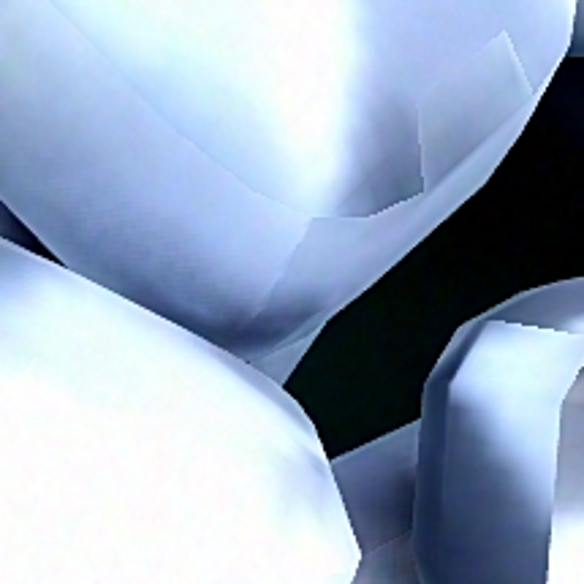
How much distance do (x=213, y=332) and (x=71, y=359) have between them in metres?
0.06

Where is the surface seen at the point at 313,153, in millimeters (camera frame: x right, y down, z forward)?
(3, -19, 333)

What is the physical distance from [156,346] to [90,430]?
1.12 inches

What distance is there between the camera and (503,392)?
34.5 centimetres

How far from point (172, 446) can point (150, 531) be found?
11mm

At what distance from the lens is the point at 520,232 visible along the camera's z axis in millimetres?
517

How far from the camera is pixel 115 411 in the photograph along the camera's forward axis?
303 mm

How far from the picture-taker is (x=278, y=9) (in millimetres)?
335

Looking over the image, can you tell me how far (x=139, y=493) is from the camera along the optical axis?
0.982ft

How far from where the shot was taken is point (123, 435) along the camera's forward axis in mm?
302

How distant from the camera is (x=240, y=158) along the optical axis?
0.33 metres

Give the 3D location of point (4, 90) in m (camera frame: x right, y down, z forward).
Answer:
(-0.043, -0.030, 0.352)

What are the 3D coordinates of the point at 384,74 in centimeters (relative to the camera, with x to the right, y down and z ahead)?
(1.3, -3.1, 33.8)

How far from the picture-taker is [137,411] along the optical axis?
0.998ft

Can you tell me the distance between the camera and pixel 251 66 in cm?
33.1
